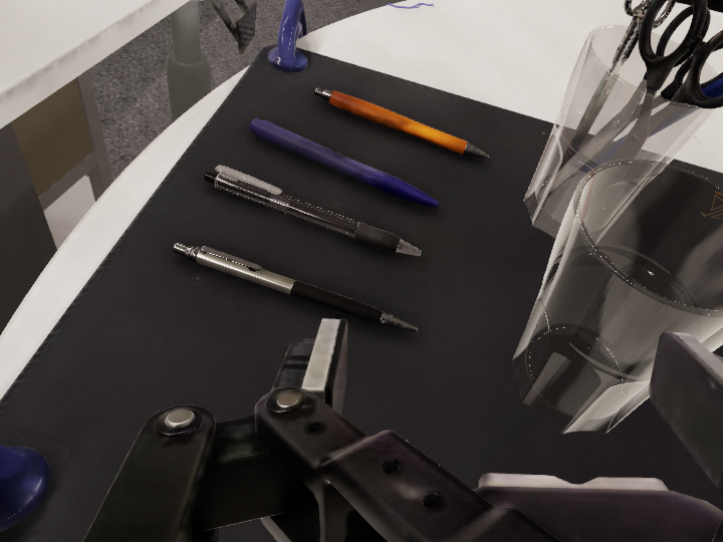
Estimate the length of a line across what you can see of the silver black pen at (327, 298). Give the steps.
True span ≈ 13.2 cm
Edge pixels: (173, 245), (417, 329)
Span in the image = √((417 - 173)² + (329 - 245)²) = 258 px
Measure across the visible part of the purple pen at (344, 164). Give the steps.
True span ≈ 13.1 cm
Edge pixels: (251, 123), (437, 205)
Span in the image = √((437 - 251)² + (205 - 123)²) = 203 px
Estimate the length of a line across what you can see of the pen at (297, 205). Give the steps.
True span ≈ 13.3 cm
Edge pixels: (206, 171), (420, 252)
Span in the image = √((420 - 206)² + (252 - 171)²) = 229 px
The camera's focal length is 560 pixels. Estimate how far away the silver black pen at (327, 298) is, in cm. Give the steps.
Distance = focal length × true span / span in the image = 560 × 13.2 / 258 = 28.7 cm
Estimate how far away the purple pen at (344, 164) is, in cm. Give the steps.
Distance = focal length × true span / span in the image = 560 × 13.1 / 203 = 36.1 cm
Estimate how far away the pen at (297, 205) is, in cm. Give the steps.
Distance = focal length × true span / span in the image = 560 × 13.3 / 229 = 32.5 cm
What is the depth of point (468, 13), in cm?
56.8
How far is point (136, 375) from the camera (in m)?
0.246
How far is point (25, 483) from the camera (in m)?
0.203
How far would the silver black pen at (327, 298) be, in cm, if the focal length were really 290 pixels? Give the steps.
Distance = focal length × true span / span in the image = 290 × 13.2 / 258 = 14.8 cm
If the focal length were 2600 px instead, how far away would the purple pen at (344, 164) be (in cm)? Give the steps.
Distance = focal length × true span / span in the image = 2600 × 13.1 / 203 = 167.8 cm
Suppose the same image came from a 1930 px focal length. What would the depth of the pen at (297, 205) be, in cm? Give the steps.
Distance = focal length × true span / span in the image = 1930 × 13.3 / 229 = 112.1 cm
